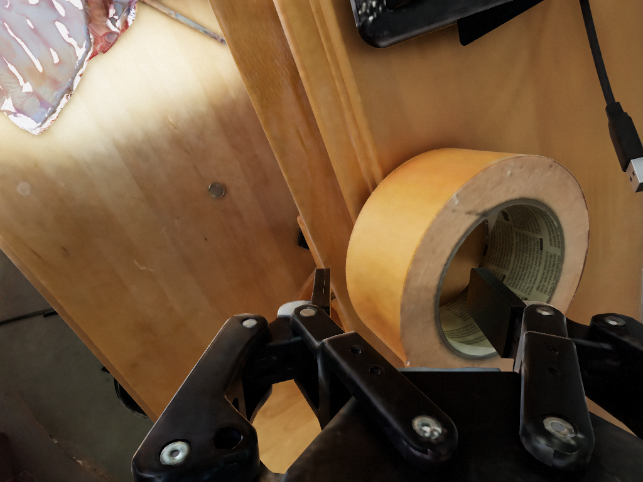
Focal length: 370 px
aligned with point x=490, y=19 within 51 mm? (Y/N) N
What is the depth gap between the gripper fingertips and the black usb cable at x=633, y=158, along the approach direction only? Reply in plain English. It's 16 mm.
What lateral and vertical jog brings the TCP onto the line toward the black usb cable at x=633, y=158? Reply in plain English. 107 mm to the right and 55 mm up to line up with the black usb cable at x=633, y=158.
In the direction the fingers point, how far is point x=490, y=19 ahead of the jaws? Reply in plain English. Around 27 mm to go.
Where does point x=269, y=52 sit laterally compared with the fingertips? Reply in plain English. It's 63 mm to the left.
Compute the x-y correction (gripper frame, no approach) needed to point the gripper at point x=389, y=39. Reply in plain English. Aligning the claw with point x=389, y=39 in the tool frame takes 8 mm to the left and 103 mm up.
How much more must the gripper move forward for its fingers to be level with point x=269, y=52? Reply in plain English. 55 mm forward.
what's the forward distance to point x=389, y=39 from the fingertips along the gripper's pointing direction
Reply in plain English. 9 mm along the approach axis.
